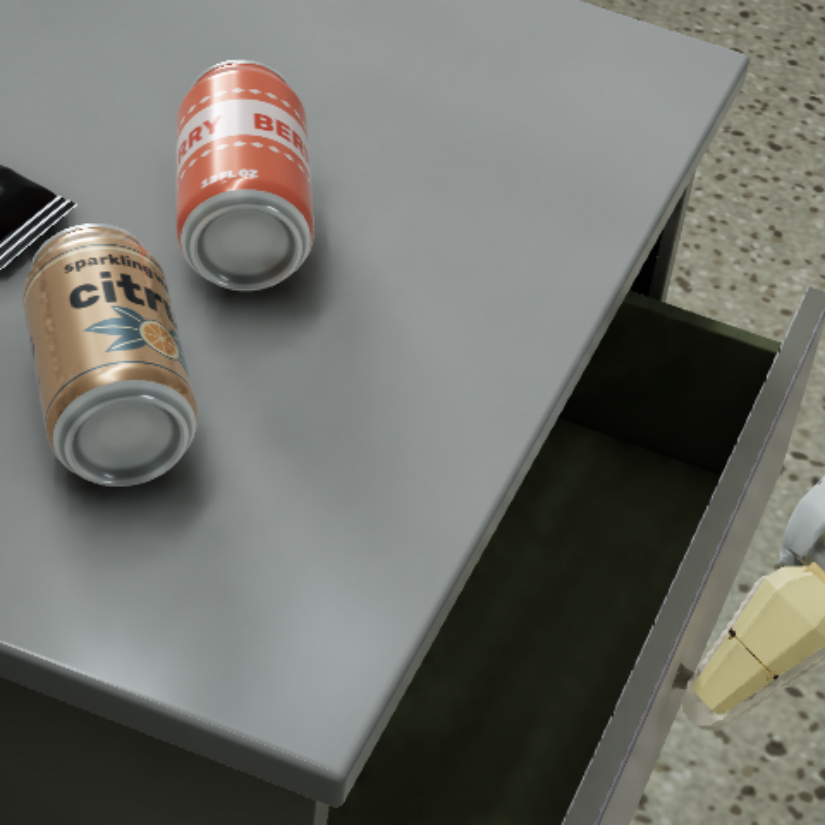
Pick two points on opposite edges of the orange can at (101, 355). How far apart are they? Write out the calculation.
Real span ≈ 6.4 cm
Edge pixels: (34, 369), (180, 340)
Apparent span = sqrt((180 - 34)^2 + (369 - 340)^2) = 149 px
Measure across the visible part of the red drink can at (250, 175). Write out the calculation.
Real span ≈ 6.4 cm
Edge pixels: (177, 175), (311, 175)
Apparent span = 311 - 177 = 134 px
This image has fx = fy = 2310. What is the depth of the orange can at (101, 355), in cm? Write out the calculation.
Depth = focal length * real span / apparent span = 2310 * 6.4 / 149 = 99.2 cm
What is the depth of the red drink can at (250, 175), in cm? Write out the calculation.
Depth = focal length * real span / apparent span = 2310 * 6.4 / 134 = 110.3 cm
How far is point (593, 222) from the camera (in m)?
1.196
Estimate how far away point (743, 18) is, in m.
2.982
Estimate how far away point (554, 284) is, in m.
1.154
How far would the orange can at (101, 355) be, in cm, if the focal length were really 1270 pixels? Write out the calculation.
Depth = focal length * real span / apparent span = 1270 * 6.4 / 149 = 54.6 cm
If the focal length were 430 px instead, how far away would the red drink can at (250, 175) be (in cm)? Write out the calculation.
Depth = focal length * real span / apparent span = 430 * 6.4 / 134 = 20.5 cm
